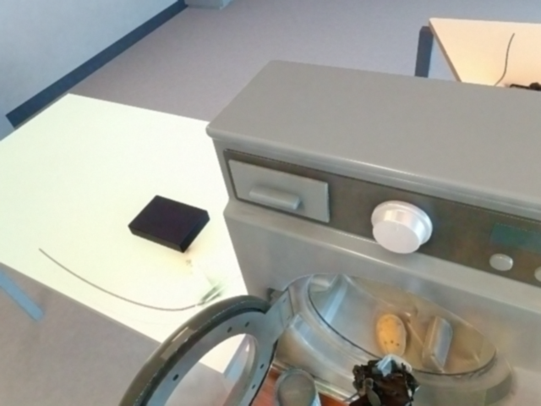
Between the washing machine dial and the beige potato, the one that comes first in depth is the washing machine dial.
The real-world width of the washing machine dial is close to 46 millimetres.
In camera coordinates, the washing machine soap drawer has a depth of 400 millimetres.
